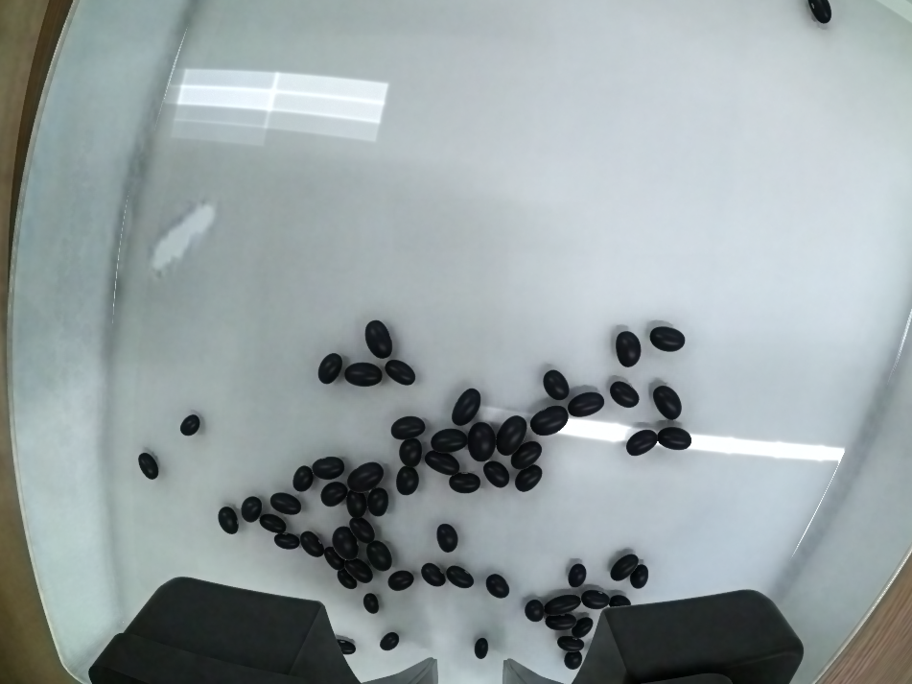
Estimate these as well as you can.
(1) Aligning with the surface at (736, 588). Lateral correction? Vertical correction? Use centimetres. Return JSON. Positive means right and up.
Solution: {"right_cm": 8.7, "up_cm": 1.8}
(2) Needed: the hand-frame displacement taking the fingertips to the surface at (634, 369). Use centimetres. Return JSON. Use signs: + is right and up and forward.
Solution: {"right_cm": 4.2, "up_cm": 9.5, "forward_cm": 0.9}
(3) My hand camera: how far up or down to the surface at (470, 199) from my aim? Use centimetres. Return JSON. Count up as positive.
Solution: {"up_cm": 13.6}
